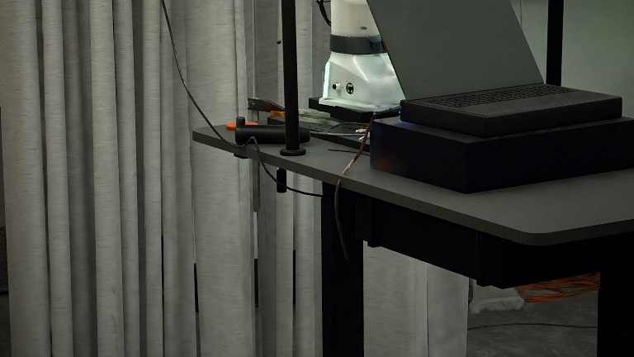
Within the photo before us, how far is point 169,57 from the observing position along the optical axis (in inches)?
176.31

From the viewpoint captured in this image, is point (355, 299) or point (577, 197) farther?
point (355, 299)

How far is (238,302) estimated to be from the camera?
456.5cm

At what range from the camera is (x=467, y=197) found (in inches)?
131.30

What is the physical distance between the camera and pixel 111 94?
438.1cm

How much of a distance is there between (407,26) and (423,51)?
0.06 metres

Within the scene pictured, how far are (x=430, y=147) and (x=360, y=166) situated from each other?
0.23 m

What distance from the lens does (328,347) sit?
417.9 cm

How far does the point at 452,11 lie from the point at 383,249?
1165 mm

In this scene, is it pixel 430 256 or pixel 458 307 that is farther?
pixel 458 307

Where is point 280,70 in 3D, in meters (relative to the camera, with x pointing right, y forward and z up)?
(-0.088, 4.597, 0.259)

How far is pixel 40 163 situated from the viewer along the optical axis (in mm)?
4366

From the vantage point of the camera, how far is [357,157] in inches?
139.97

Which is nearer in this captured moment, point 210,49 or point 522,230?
point 522,230

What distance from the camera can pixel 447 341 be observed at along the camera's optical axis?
497.6 centimetres

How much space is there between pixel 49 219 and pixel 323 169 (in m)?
1.03

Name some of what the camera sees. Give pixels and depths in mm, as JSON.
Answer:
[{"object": "black box", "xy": [572, 143], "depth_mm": 3469}, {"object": "laptop", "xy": [456, 70], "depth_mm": 3621}]

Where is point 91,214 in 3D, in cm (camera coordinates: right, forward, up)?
(-53.6, 454.1, -8.5)
